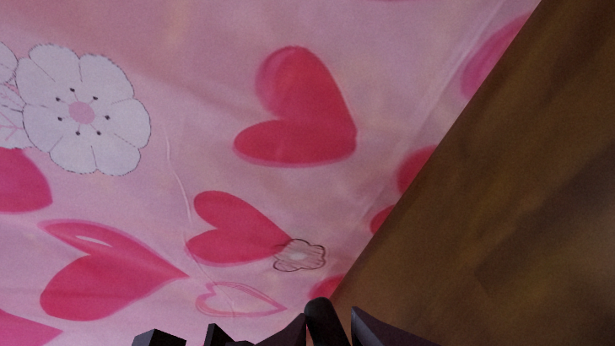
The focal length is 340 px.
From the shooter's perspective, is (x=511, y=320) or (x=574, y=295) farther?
(x=511, y=320)

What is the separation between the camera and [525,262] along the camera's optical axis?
0.250 meters

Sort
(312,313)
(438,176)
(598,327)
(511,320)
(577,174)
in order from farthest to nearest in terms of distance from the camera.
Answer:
1. (438,176)
2. (511,320)
3. (577,174)
4. (598,327)
5. (312,313)

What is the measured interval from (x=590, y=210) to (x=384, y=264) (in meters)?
0.272

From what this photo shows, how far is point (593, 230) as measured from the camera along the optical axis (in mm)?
208

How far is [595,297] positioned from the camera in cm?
20.0

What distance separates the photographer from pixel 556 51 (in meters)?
0.261

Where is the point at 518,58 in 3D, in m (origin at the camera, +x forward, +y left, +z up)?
(0.299, -0.196, 0.106)

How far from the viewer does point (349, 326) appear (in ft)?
1.684

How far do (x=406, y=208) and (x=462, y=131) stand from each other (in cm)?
12.5

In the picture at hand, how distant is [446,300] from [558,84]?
0.693ft

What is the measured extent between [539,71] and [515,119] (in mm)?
43

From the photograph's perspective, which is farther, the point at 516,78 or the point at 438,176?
the point at 438,176

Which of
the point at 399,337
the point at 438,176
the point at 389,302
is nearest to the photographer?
the point at 399,337

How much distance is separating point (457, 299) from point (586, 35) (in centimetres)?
23.8

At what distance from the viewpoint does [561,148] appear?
240 millimetres

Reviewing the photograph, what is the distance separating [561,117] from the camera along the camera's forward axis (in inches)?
9.64

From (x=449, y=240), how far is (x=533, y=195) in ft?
0.334

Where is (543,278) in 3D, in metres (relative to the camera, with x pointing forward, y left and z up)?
(0.234, -0.165, -0.073)

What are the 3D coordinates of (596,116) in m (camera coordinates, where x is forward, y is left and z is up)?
(0.220, -0.196, 0.039)

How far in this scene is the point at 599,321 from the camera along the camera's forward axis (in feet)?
0.643

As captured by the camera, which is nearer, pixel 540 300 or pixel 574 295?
pixel 574 295

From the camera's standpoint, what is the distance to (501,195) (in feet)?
0.935
